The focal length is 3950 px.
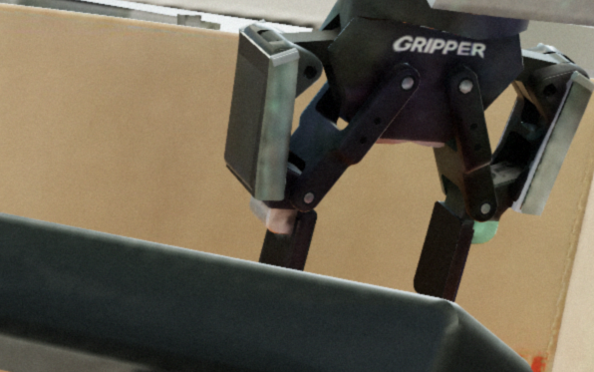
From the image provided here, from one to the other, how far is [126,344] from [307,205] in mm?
578

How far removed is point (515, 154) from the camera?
1.531 m

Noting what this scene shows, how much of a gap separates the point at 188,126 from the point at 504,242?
168 millimetres

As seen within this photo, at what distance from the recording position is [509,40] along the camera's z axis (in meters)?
1.482

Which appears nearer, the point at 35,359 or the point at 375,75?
the point at 35,359

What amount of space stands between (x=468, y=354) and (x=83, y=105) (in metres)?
0.769

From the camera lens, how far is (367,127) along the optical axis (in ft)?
4.799

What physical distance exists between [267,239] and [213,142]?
15.7 centimetres

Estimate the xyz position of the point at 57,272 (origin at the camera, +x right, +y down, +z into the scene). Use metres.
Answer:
(-0.055, 0.020, 0.912)

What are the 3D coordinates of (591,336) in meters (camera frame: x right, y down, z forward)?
(0.131, 0.067, 1.755)

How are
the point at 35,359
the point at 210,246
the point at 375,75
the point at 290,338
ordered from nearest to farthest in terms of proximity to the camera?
1. the point at 290,338
2. the point at 35,359
3. the point at 375,75
4. the point at 210,246

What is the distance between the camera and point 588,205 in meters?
1.738

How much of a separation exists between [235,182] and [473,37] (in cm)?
23.5

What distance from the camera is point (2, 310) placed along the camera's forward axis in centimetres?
91.5

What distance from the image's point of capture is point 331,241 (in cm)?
168.4

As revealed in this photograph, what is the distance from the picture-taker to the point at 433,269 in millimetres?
1525

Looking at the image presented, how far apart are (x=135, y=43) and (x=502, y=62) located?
0.640 feet

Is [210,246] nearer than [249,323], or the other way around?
[249,323]

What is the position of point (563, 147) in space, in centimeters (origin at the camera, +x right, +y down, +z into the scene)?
(10.1, -1.5, 150.6)

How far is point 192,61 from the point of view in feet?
5.353

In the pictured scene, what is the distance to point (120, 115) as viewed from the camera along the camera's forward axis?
1622 mm

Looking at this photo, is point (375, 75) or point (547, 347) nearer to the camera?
point (375, 75)

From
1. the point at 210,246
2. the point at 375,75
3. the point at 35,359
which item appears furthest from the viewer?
the point at 210,246
